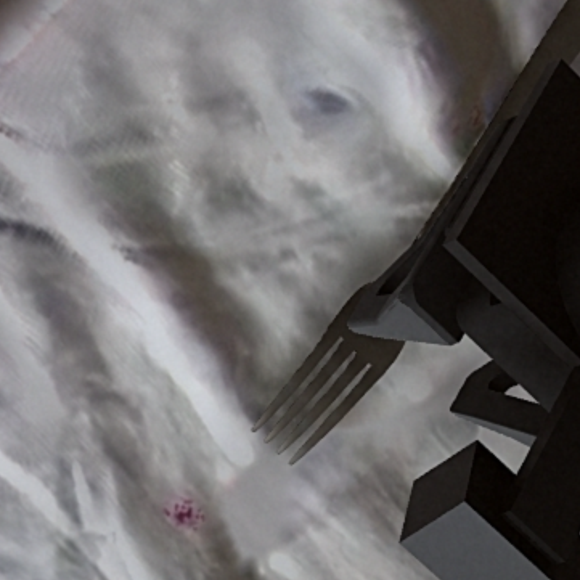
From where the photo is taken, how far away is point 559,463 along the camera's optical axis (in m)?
0.746

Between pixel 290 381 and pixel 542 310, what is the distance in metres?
0.149

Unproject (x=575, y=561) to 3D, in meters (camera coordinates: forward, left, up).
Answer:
(0.752, -0.071, -0.067)

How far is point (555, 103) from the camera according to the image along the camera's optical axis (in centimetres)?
79.0

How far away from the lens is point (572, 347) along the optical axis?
30.56 inches

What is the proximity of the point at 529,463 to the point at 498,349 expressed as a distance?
0.056 meters

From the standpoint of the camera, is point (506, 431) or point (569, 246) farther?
point (506, 431)

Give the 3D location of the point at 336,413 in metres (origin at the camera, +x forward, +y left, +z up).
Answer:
(0.912, -0.014, -0.037)

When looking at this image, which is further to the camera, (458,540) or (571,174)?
(571,174)

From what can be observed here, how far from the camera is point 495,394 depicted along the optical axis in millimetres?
863

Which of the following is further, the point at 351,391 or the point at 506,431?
the point at 351,391

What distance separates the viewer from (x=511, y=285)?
0.769 metres

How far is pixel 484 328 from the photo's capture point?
0.787 m

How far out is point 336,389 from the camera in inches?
35.85

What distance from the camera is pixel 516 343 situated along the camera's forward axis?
2.582 ft

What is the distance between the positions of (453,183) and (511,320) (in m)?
0.164

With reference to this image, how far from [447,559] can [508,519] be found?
0.018 meters
